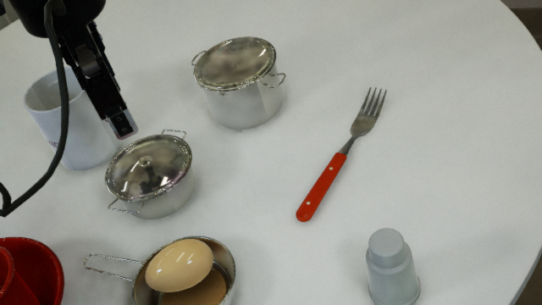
> Tell me if the point at (317, 19) is nearer to the camera than 60 cm.
no
> depth of the silver lid at (148, 160)
(in centimetres) Just the number.
71.3
> How far does the brown egg at (174, 259) sit from the fork at (306, 212) (centimetres)? Just the number.
14.0
